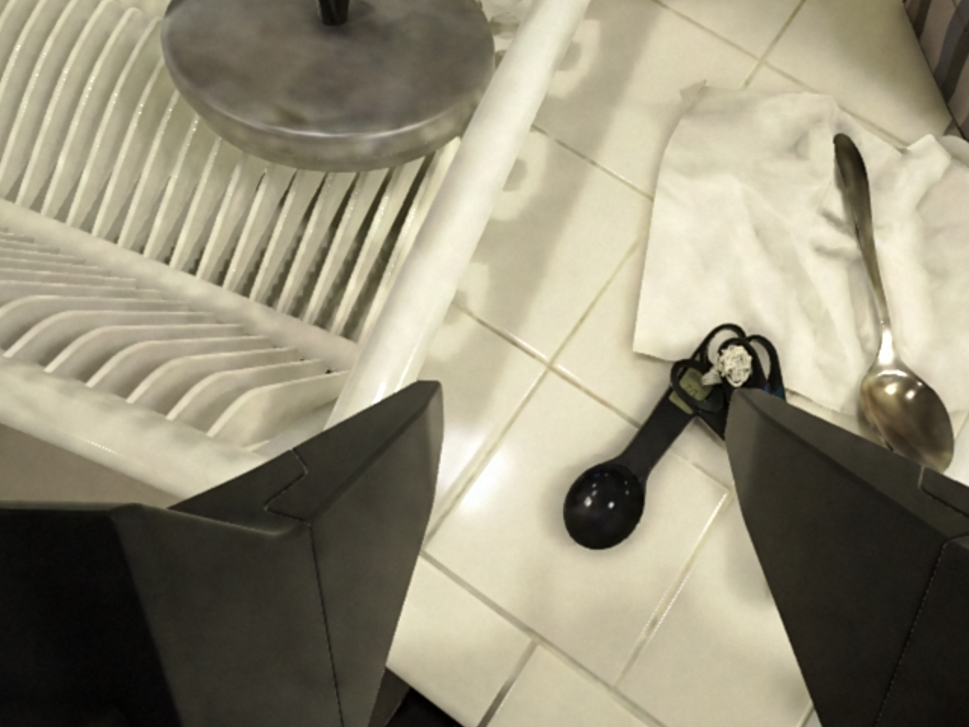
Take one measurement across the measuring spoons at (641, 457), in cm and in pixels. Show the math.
Physical span ≈ 13.6 cm
Opposite edges: (564, 524), (773, 344)
Span in pixels = √((773 − 564)² + (524 − 344)²) = 276 px
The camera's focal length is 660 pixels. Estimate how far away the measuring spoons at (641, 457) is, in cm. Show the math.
Depth = focal length × physical span / span in pixels = 660 × 13.6 / 276 = 32.5 cm
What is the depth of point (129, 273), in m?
0.326
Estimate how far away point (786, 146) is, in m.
0.362
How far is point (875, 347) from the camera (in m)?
0.334
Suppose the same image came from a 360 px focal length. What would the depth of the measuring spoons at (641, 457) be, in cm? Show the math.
Depth = focal length × physical span / span in pixels = 360 × 13.6 / 276 = 17.7 cm
